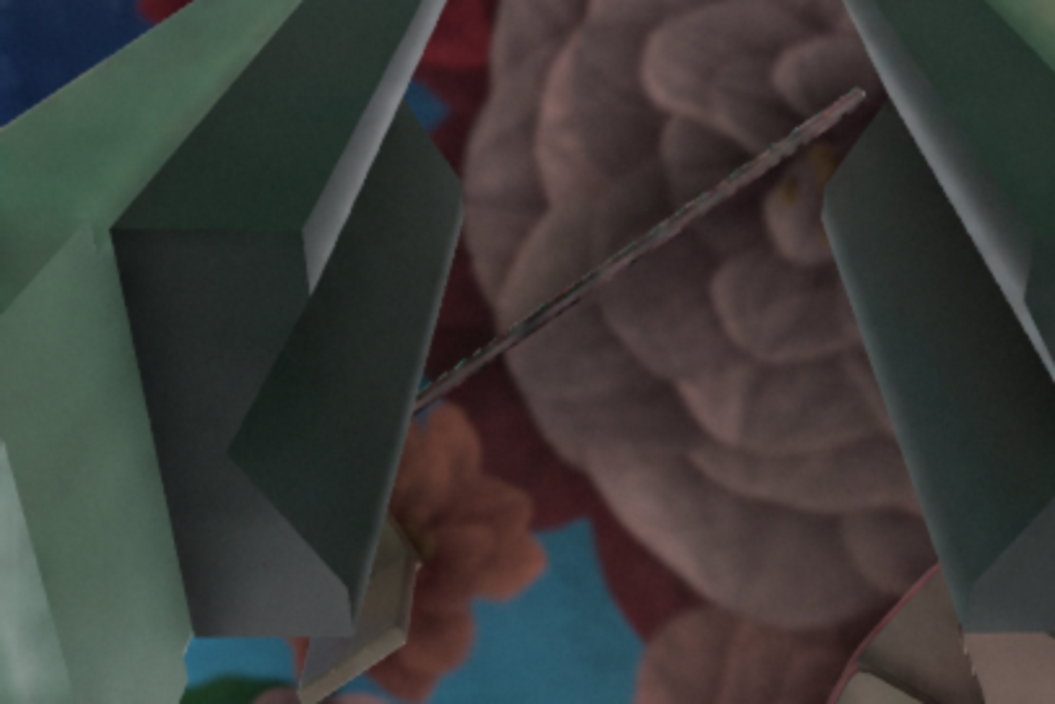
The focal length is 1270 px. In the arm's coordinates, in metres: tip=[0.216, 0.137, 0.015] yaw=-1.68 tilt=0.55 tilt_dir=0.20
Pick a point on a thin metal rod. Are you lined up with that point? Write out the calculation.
Thin metal rod: pixel (786, 146)
Where the gripper would land: (718, 189)
Error right in the picture ≈ 0.008 m
Error up in the picture ≈ 0.006 m
Picture right, in the arm's axes = (cos(yaw), sin(yaw)) = (cos(-1.68), sin(-1.68)) = (-0.109, -0.994)
Picture up, in the arm's axes = (-sin(yaw), cos(yaw)) = (0.994, -0.109)
Move = error right × picture right + error up × picture up = 0.008 × (-0.109, -0.994) + 0.006 × (0.994, -0.109) = (0.005, -0.009) m
Target = tip + move = (0.216, 0.137) + (0.005, -0.009) = (0.221, 0.128) m
Distance to move = √(0.005² + (-0.009)²) = 0.010 m
Lined up (within 0.02 m)? 0.010 < 0.02, so yes
